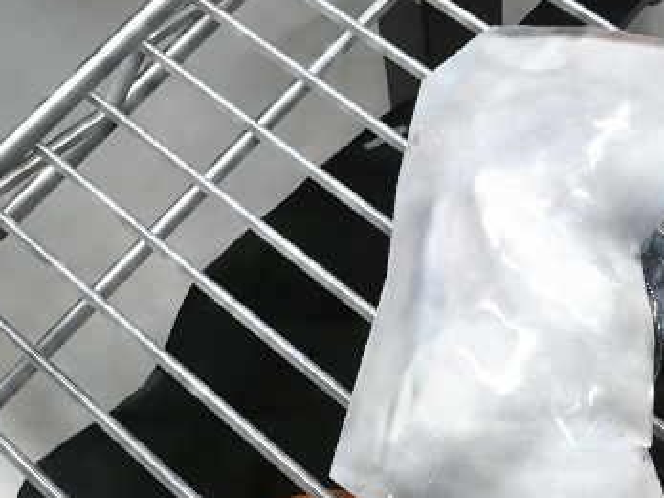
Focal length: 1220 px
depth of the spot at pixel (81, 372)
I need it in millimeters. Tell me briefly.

The distance from the camera to the spot at pixel (81, 372) is 1049 millimetres.

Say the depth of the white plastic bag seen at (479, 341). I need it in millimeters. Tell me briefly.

The white plastic bag seen at (479, 341) appears at a camera distance of 231 millimetres.

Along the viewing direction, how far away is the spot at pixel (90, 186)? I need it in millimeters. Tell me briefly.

The camera sees the spot at pixel (90, 186) at a depth of 316 millimetres.

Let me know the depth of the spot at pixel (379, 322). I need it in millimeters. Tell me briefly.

The z-distance from the camera to the spot at pixel (379, 322) is 262 millimetres.

